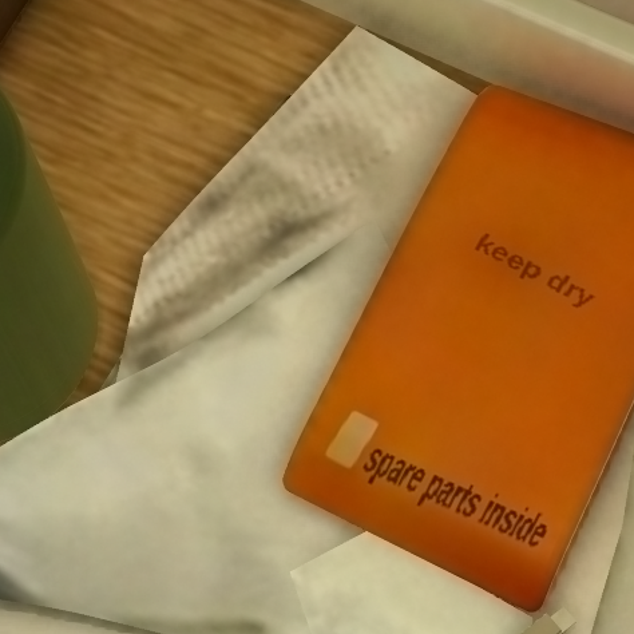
Looking at this photo, what's the depth of the spot at column 500, row 464? In cm, please. Use a full sentence.
Answer: The spot at column 500, row 464 appears at a camera distance of 73.0 cm.
Distance of the spot at column 519, row 163 from the lens? In cm, please. Use a full sentence.
Answer: In camera coordinates, the spot at column 519, row 163 has a depth of 77.4 cm.
The spot at column 519, row 163 to the spot at column 500, row 464, how far? In cm, please. Use a full sentence.
Answer: Going straight from the spot at column 519, row 163 to the spot at column 500, row 464 covers 11.1 cm.
What distance separates the orange packet at column 545, row 207 from the spot at column 475, row 607? In cm, please. Use a full sentence.
Answer: In the real scene, the orange packet at column 545, row 207 and the spot at column 475, row 607 are separated by 14.2 cm, point to point.
